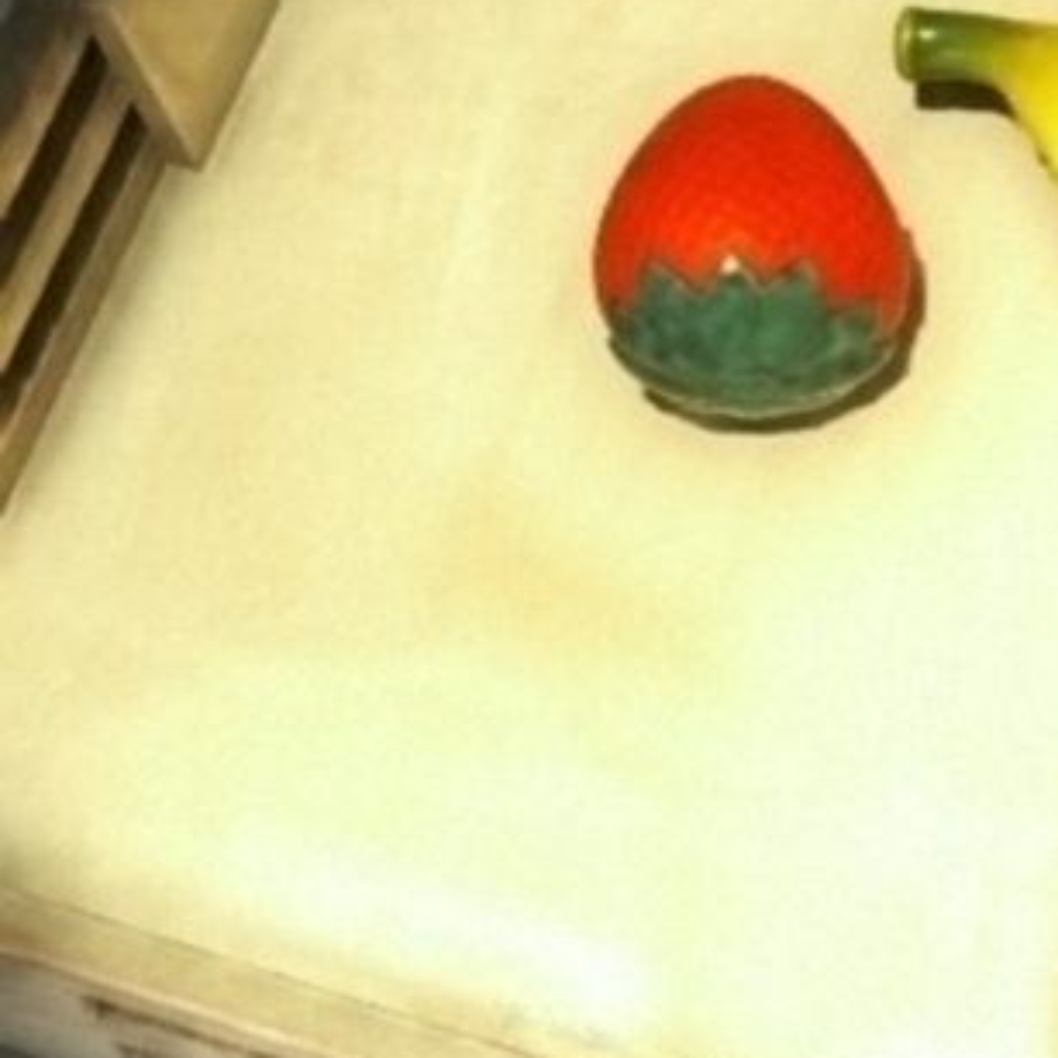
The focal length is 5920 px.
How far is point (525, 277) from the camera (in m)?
0.86
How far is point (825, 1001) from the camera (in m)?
0.81
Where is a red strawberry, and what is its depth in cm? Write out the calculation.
Pixel: (773, 294)
Endpoints: (751, 75), (751, 416)
Span in pixels = 416 - 75 = 341 px
Physical span: about 4.8 cm
Distance from the camera = focal length * physical span / span in pixels = 5920 * 4.8 / 341 = 83.3 cm
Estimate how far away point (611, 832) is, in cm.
82.4
